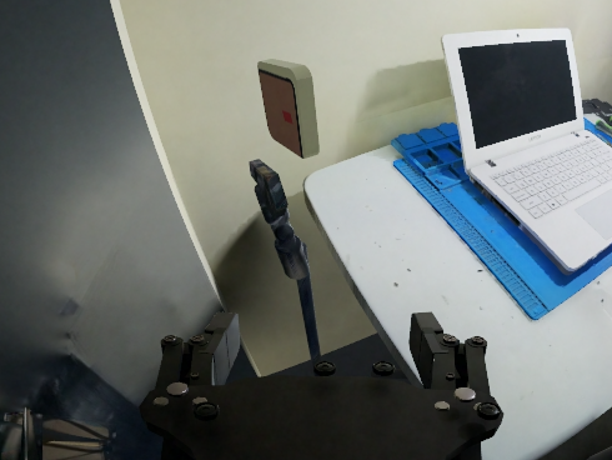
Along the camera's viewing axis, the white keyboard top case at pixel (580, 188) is 17.6 in out.
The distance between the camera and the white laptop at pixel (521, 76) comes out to 19.3 in.
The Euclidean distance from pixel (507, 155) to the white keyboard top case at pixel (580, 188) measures 4.7 in.
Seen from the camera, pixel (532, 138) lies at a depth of 20.5 in.
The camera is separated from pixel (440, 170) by 20.6 in.
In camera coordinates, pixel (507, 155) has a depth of 20.2 in.
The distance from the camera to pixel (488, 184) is 18.4 in.
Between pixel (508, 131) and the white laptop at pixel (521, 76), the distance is 3.6 in.
